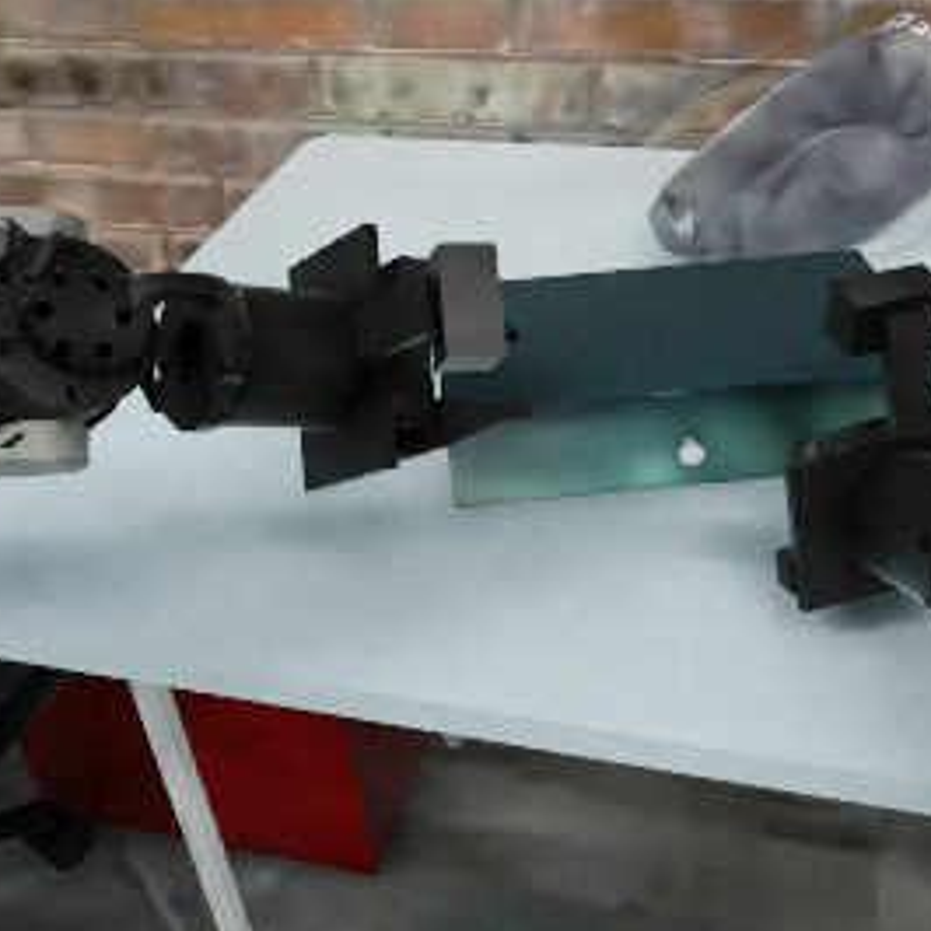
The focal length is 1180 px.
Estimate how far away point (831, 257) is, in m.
0.67
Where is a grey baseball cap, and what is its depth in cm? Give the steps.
Location: (894, 134)
Opposite edges: (784, 81), (906, 247)
Size in the image = sqrt((906 - 784)^2 + (247 - 81)^2) = 206 px
Real size: about 14.4 cm
Distance = focal length * real size / size in the image = 1180 * 14.4 / 206 = 82.5 cm
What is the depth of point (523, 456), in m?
0.59
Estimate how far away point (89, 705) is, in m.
1.23
